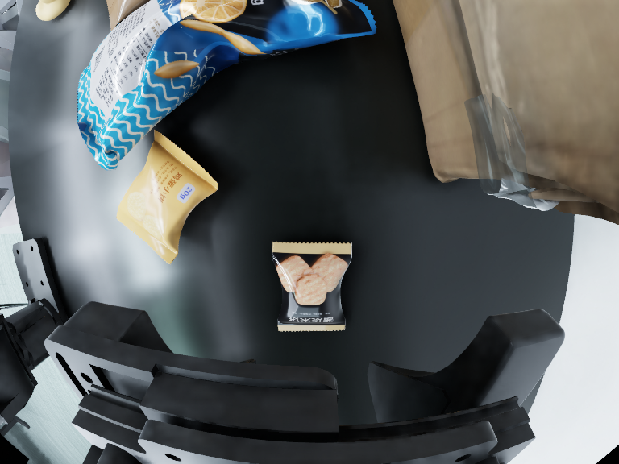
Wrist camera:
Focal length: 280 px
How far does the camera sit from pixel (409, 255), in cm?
20.4 cm

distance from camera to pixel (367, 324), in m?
0.217 m

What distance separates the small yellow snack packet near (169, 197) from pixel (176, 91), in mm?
69 mm

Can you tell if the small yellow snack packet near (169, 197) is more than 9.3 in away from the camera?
no

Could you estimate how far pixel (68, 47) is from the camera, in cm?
16.2 cm

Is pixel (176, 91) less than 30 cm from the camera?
yes

